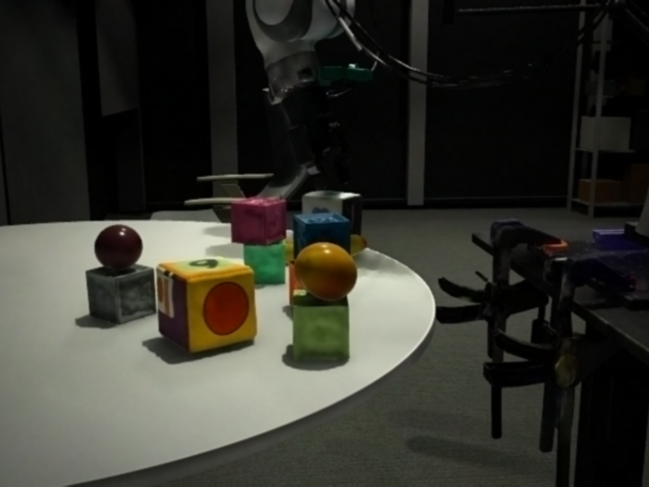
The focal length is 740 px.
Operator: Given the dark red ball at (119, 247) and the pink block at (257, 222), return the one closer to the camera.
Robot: the dark red ball
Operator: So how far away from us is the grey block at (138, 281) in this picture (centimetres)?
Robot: 83.3 centimetres
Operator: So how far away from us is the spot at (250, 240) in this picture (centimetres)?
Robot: 96.6 centimetres
